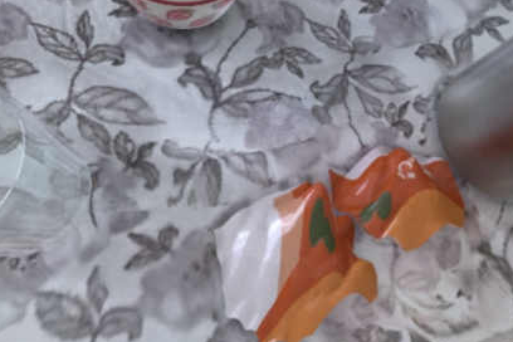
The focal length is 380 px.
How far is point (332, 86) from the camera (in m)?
0.33
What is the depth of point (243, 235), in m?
0.27
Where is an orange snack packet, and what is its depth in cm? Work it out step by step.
Location: (287, 243)
Endpoints: (225, 301), (354, 228)
Size in the image = √((354 − 225)² + (301 − 228)²) = 148 px
Physical size ≈ 10.2 cm
Distance = focal length × physical size / size in the image = 380 × 10.2 / 148 = 26.2 cm
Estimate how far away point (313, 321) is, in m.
0.24
